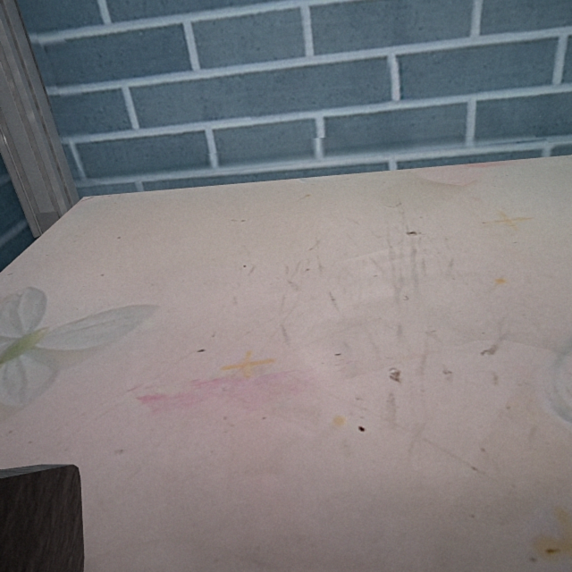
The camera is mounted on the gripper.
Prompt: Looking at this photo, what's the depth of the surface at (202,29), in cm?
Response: 39.7 centimeters

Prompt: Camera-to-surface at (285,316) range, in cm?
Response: 25.7 centimeters

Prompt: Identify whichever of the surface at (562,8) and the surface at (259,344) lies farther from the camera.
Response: the surface at (562,8)

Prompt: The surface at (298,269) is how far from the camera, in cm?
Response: 29.7 centimeters

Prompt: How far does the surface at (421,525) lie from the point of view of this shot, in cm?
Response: 15.3 centimeters

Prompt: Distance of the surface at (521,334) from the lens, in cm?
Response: 22.4 centimeters

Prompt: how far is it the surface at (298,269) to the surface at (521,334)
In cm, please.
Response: 12.4 centimeters

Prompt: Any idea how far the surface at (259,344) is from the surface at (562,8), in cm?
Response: 33.4 centimeters

